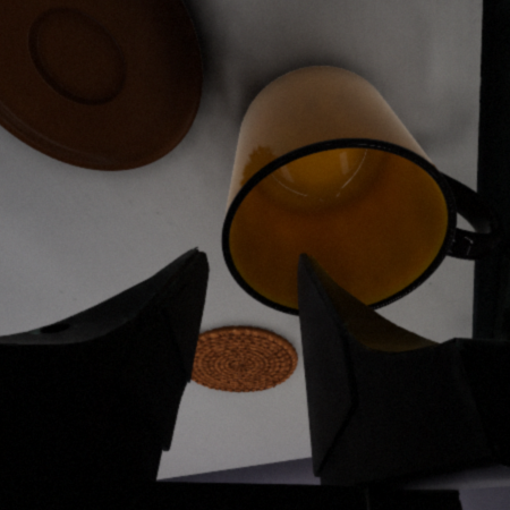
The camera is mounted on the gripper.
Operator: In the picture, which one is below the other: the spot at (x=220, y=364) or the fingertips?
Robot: The spot at (x=220, y=364)
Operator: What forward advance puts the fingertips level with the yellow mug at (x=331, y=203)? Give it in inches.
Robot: Around 2.7 in
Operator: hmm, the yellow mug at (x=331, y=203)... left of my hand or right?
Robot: Right
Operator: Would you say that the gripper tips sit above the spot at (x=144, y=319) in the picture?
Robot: Yes
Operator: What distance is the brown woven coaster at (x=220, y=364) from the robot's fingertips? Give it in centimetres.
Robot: Around 23.7 cm
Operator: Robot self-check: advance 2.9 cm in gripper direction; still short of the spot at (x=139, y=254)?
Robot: Yes
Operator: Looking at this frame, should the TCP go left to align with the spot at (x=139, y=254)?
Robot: Yes
